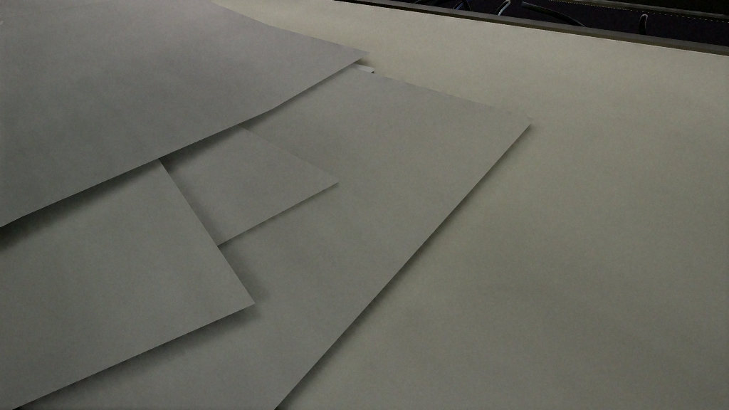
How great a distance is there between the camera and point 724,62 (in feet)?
0.76

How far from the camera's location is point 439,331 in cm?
7.6

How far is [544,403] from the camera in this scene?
0.218 ft

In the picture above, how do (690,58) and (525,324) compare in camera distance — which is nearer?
(525,324)

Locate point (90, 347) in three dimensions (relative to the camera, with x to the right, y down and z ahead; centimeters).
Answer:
(-3.8, 2.0, 6.1)

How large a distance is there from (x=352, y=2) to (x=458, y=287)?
26.1 cm

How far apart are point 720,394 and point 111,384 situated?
0.299 ft

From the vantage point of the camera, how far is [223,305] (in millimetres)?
69

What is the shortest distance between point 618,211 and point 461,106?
62mm

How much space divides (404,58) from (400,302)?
0.15 meters

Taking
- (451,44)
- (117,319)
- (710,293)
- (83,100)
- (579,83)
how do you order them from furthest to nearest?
1. (451,44)
2. (579,83)
3. (83,100)
4. (710,293)
5. (117,319)

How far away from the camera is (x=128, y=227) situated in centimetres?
8.2

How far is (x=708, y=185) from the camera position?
0.12m

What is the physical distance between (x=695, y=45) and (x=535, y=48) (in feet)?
0.32

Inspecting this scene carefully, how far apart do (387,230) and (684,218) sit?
75 millimetres

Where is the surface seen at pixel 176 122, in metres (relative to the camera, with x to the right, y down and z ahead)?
(-0.049, -0.022, 0.117)

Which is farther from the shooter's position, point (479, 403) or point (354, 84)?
point (354, 84)

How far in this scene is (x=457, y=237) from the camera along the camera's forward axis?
98 millimetres

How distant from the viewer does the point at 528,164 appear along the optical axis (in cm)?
12.7

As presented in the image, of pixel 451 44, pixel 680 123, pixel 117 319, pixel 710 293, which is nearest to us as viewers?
pixel 117 319

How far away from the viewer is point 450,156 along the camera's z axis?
12.1cm

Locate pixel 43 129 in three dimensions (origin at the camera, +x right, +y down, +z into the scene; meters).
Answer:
(-0.074, -0.017, 0.102)
